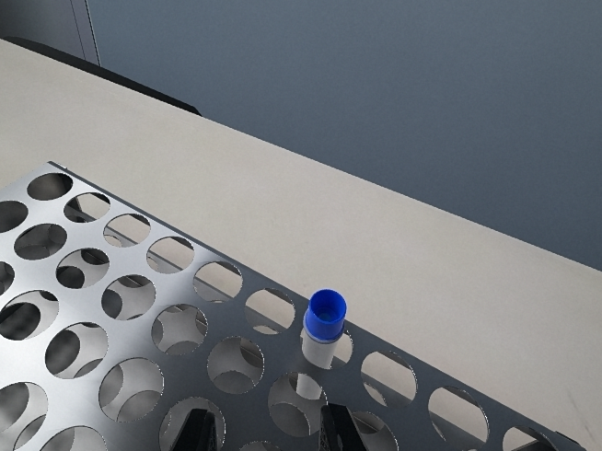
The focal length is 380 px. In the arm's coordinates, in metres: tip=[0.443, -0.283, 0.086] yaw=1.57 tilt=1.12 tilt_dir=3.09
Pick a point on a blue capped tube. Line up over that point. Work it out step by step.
Blue capped tube: at (318, 353)
Spot straight below the gripper: below the picture
Error right in the picture ≈ 0.020 m
Error up in the picture ≈ 0.032 m
Picture right, in the arm's axes = (cos(yaw), sin(yaw)) = (cos(1.57), sin(1.57)) = (0.001, 1.000)
Picture up, in the arm's axes = (-sin(yaw), cos(yaw)) = (-1.000, 0.001)
Move = error right × picture right + error up × picture up = 0.020 × (0.001, 1.000) + 0.032 × (-1.000, 0.001) = (-0.032, 0.020) m
Target = tip + move = (0.443, -0.283) + (-0.032, 0.020) = (0.411, -0.263) m
Distance to move = √((-0.032)² + 0.020²) = 0.038 m
Lined up before moving (within 0.02 m)? 0.038 ≥ 0.02, so no
